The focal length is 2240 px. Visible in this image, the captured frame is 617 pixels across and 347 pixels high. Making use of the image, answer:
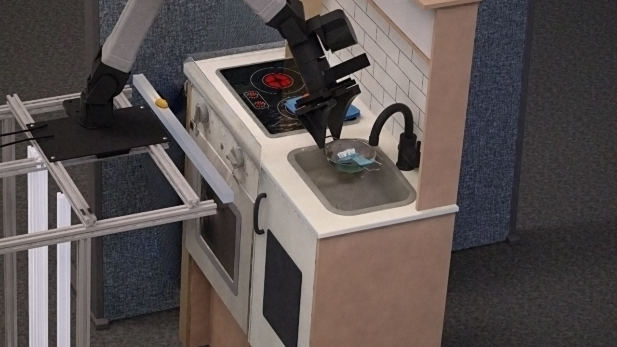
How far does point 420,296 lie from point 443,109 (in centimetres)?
40.2

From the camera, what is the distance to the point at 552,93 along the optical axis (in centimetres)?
586.3

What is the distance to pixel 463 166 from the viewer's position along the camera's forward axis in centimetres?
509.0

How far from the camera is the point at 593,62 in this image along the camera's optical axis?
19.753 feet

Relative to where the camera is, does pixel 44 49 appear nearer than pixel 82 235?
No

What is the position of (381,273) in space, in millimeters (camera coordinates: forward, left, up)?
(4107, -133, -183)

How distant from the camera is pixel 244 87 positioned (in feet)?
14.460

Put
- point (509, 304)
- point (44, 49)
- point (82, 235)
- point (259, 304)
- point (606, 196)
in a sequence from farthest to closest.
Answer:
point (44, 49)
point (606, 196)
point (509, 304)
point (259, 304)
point (82, 235)

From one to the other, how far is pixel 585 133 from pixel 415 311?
5.348 feet

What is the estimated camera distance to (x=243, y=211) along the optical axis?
4.330m

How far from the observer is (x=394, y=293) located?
13.600 feet

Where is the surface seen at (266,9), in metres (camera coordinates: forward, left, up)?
(4.066, 0.077, 0.297)

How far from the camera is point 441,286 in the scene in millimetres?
4186

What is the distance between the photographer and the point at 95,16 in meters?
4.523

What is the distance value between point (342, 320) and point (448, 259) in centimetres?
22.9

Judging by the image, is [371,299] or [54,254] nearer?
[371,299]

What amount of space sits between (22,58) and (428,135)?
6.940 feet
